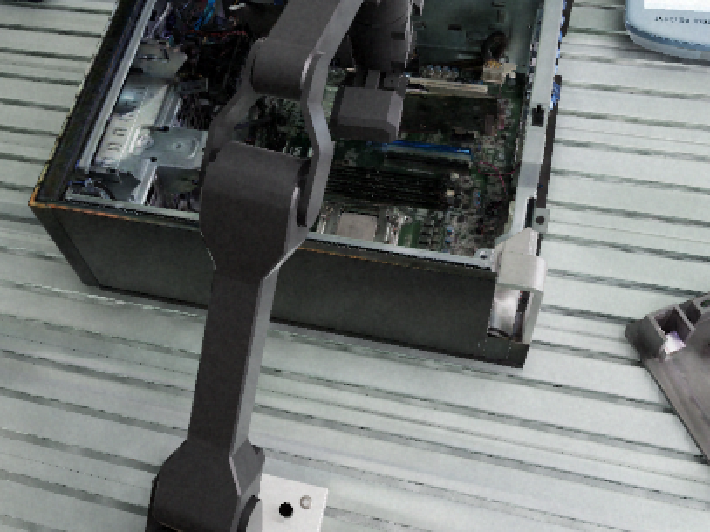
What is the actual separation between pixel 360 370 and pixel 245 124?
0.988 ft

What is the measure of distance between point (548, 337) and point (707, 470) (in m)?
0.173

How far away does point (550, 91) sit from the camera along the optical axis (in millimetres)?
844

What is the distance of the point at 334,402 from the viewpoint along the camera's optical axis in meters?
0.901

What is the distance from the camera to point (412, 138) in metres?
1.009

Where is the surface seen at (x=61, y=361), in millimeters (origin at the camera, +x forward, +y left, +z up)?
(934, 307, -101)

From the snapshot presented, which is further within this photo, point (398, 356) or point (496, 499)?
point (398, 356)

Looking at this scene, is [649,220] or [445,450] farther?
[649,220]

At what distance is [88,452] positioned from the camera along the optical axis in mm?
900

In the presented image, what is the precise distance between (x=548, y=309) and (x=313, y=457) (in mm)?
279

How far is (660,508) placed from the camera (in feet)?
2.775

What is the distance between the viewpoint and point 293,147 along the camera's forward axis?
39.85 inches

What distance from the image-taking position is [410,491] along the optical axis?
86.0 centimetres

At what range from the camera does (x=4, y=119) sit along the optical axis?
1086 mm

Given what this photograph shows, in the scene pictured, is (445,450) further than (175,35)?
No

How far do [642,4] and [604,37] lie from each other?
0.056 meters

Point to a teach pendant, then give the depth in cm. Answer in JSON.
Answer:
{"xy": [688, 2], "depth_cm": 104.8}

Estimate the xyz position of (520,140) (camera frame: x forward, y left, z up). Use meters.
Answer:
(0.906, -0.158, 0.123)
